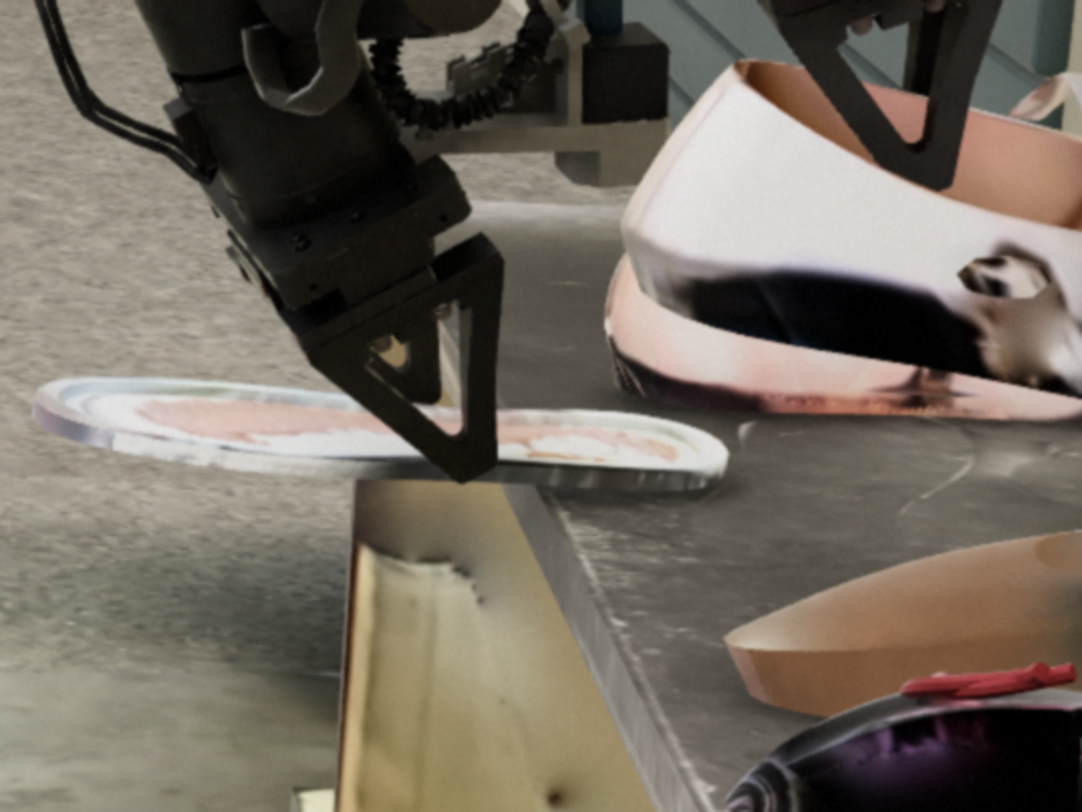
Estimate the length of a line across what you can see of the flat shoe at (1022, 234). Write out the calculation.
Actual span ≈ 8.9 cm
Opposite edges: (995, 380), (1052, 76)
Span in the image = √((1052 − 995)² + (380 − 76)²) = 309 px
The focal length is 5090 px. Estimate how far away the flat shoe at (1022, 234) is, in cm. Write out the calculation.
Distance from the camera = focal length × actual span ÷ span in the image = 5090 × 8.9 ÷ 309 = 146.6 cm
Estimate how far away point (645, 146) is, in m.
1.601
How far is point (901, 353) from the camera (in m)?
1.367
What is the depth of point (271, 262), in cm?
155.1
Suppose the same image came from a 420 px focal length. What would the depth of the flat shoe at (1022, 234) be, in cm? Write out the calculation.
Distance from the camera = focal length × actual span ÷ span in the image = 420 × 8.9 ÷ 309 = 12.1 cm
